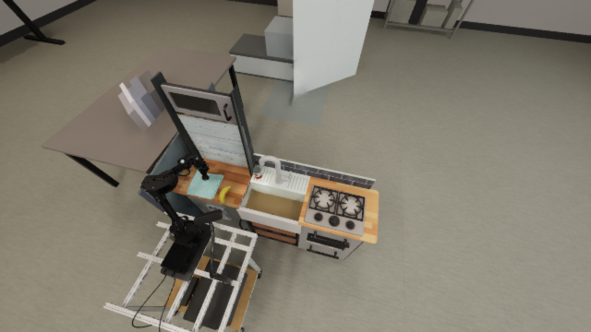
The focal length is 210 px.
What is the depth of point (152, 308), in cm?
102.4
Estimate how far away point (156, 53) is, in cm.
185.9
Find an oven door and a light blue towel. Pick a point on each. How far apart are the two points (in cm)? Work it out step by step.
Oven door: at (338, 248), depth ~ 125.1 cm
Light blue towel: at (200, 185), depth ~ 113.0 cm
Difference across the image ~ 85.9 cm
Depth difference = 125.1 - 113.0 = 12.1 cm
Total distance = sqrt(difference across the image**2 + depth difference**2) = sqrt(85.9**2 + 12.1**2) = 86.7 cm
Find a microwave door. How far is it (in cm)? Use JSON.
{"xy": [197, 104], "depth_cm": 89.1}
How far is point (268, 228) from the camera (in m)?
1.325
